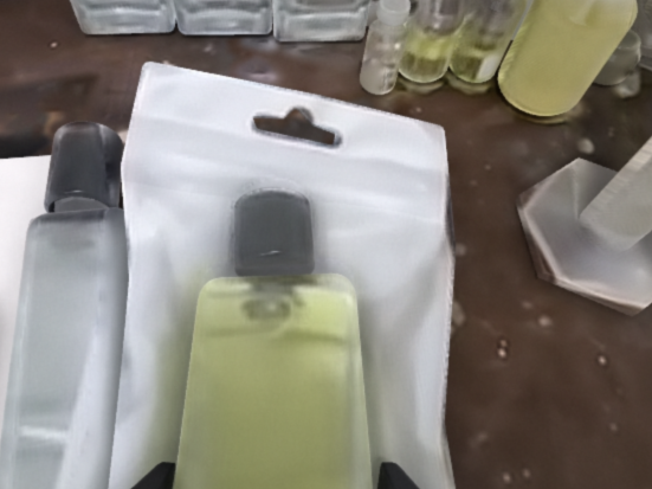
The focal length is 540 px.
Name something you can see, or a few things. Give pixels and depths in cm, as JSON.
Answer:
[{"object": "yellow capped plastic bottle", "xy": [536, 59], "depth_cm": 17.6}, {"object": "translucent plastic measuring cylinder", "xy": [580, 216], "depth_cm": 17.2}]

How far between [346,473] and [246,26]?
0.162m

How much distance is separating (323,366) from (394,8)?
0.115 m

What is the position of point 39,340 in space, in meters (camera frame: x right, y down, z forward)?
(-0.061, 0.020, 0.112)

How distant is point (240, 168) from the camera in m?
0.131

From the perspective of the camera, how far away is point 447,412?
0.486ft

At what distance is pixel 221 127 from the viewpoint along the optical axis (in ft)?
0.432

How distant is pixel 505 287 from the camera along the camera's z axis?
0.543 ft

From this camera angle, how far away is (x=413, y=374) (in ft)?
0.399

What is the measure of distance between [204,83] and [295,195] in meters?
0.040

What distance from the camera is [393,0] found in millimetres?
165

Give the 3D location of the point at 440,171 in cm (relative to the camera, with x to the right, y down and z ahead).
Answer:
(3.1, -2.0, 14.7)

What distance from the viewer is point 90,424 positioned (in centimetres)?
10.6

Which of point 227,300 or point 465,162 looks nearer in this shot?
point 227,300

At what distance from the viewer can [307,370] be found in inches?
4.10

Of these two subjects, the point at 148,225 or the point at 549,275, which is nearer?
the point at 148,225

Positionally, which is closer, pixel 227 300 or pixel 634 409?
pixel 227 300
